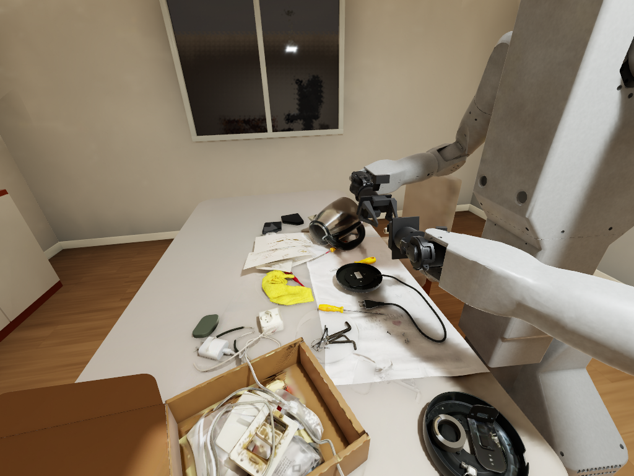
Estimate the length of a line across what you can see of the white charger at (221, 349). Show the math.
Actual size ~ 8.2 cm
Opposite edges: (201, 345), (233, 352)
Size in pixels = sqrt((233 - 201)**2 + (352 - 345)**2) = 33 px
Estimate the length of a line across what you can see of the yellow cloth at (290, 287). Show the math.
Actual size ~ 14.6 cm
Opposite edges: (262, 287), (308, 287)
Size in pixels = 308 - 262 = 46 px
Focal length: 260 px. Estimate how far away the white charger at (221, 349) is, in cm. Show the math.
Distance = focal length * actual size / size in pixels = 260 * 8.2 / 33 = 64.6 cm
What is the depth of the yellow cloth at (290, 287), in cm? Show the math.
Distance = focal length * actual size / size in pixels = 260 * 14.6 / 46 = 82.5 cm
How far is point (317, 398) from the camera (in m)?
0.53
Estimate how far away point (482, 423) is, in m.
0.47
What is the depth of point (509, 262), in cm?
40.2
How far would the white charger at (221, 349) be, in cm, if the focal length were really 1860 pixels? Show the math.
Distance = focal length * actual size / size in pixels = 1860 * 8.2 / 33 = 462.2 cm
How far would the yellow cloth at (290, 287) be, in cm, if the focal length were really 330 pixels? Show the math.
Distance = focal length * actual size / size in pixels = 330 * 14.6 / 46 = 104.7 cm
